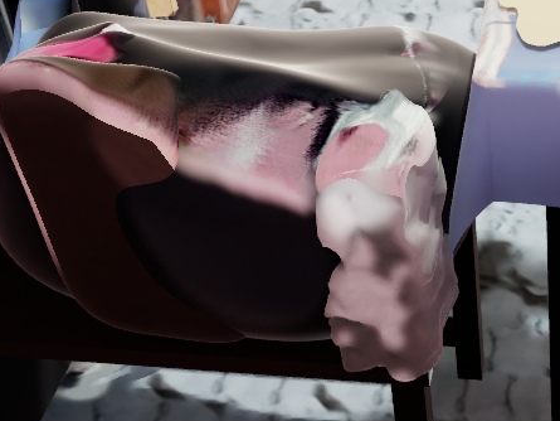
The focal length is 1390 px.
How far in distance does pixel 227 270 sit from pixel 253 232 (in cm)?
6.5

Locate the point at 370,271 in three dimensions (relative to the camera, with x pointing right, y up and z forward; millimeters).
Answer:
(88, -59, 1355)

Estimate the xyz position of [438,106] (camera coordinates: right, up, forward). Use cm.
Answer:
(15.7, 10.3, 138.0)

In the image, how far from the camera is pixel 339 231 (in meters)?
1.326

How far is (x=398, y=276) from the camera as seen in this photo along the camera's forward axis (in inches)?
53.15

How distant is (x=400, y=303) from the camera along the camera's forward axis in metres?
1.373

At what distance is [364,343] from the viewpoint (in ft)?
4.691

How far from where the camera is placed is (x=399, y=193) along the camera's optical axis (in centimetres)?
131.1

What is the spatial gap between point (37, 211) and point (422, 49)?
465 mm

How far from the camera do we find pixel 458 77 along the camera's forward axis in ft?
4.822

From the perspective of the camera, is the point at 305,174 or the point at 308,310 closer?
the point at 305,174

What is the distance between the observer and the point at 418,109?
1.337 meters

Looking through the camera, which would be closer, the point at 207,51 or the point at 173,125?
the point at 173,125

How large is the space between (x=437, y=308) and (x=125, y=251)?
1.055 feet

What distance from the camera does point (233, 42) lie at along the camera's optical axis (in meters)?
1.597

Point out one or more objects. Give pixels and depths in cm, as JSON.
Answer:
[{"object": "dark cushion", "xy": [120, 125], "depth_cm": 130.7}]

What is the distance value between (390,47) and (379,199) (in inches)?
11.80

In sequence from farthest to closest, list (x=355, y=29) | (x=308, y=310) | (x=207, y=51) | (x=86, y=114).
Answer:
(x=355, y=29) > (x=207, y=51) > (x=308, y=310) > (x=86, y=114)
